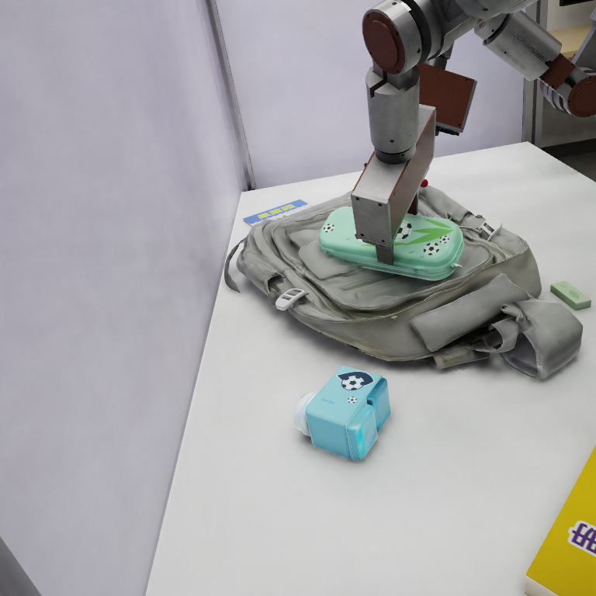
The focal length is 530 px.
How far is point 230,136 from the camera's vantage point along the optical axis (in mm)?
1294

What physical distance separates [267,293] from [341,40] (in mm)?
757

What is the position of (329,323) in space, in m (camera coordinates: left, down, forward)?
(-0.037, 0.031, 0.630)

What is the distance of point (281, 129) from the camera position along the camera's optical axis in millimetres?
1322

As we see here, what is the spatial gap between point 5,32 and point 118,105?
0.198 meters

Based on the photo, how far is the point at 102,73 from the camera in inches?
20.48

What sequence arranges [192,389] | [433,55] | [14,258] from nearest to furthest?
[14,258], [433,55], [192,389]

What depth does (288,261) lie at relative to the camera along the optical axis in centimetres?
80.8

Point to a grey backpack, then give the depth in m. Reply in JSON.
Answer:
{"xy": [416, 320], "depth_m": 0.593}

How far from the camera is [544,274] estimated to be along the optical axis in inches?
29.40

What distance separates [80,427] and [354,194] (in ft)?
1.194

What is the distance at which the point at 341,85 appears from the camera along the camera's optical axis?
4.180 feet

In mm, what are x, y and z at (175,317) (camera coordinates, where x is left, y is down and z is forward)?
(145, 23, 634)

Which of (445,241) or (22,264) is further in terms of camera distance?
(445,241)

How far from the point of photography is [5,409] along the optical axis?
0.966 ft

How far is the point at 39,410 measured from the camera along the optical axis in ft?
1.074

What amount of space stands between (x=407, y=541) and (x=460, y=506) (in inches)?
2.23

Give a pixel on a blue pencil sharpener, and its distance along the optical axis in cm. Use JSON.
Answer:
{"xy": [339, 407], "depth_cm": 51.4}

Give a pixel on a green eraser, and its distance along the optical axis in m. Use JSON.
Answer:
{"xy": [565, 288], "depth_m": 0.687}

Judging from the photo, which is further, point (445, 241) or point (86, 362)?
point (445, 241)
